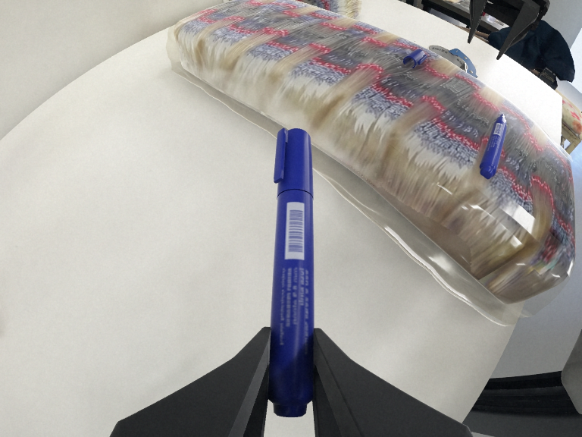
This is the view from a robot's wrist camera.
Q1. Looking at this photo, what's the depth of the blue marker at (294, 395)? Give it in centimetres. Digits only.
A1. 8.5

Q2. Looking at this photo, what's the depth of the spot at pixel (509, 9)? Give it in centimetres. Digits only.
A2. 21.4

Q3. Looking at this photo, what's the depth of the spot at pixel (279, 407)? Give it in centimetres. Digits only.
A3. 8.5

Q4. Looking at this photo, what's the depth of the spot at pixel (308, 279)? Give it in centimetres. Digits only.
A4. 10.8

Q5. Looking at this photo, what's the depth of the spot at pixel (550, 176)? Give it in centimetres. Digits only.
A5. 21.9

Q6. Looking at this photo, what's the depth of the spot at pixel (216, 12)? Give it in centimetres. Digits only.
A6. 38.4

